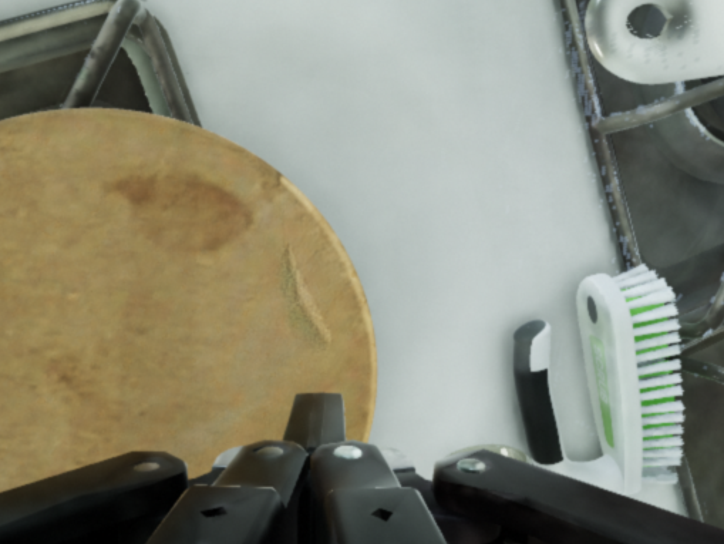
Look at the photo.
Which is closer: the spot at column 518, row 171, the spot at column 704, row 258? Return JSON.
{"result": "spot at column 518, row 171"}

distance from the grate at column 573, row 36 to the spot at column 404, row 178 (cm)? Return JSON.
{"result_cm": 10.0}

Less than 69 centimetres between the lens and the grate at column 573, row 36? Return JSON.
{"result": true}

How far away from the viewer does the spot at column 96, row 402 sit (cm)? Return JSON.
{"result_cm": 20.8}

